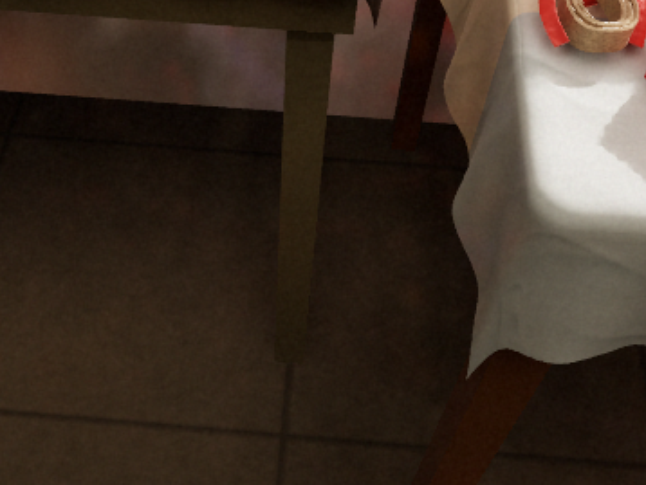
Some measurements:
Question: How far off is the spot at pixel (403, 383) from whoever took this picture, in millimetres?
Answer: 1147 mm

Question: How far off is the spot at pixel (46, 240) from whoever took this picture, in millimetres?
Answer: 1253 mm

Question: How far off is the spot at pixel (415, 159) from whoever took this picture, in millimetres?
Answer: 1400 mm

